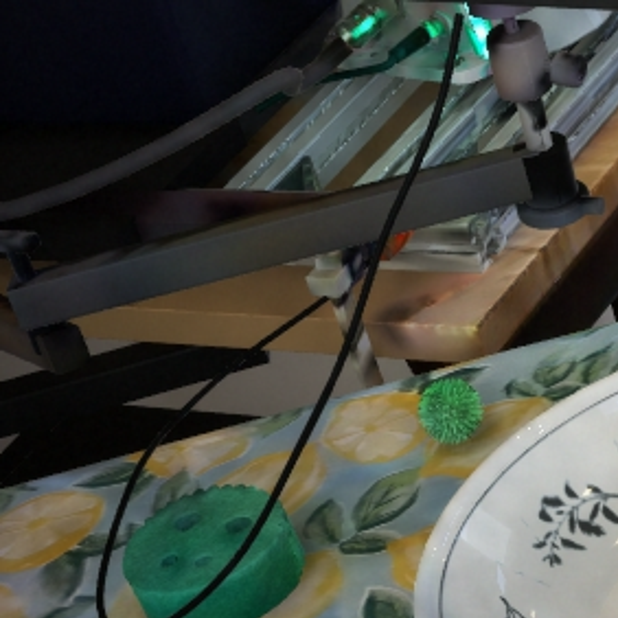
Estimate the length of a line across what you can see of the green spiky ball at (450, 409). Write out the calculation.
True span ≈ 3.7 cm
Edges: (433, 435), (468, 383)
Span in the image = √((468 − 433)² + (435 − 383)²) = 63 px
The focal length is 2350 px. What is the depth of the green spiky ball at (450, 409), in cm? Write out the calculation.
Distance = focal length × true span ÷ span in the image = 2350 × 3.7 ÷ 63 = 138.0 cm
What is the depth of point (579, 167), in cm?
162.9
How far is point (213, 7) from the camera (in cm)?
171.2
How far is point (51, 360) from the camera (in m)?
1.135
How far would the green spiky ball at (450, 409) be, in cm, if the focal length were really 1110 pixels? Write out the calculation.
Distance = focal length × true span ÷ span in the image = 1110 × 3.7 ÷ 63 = 65.2 cm
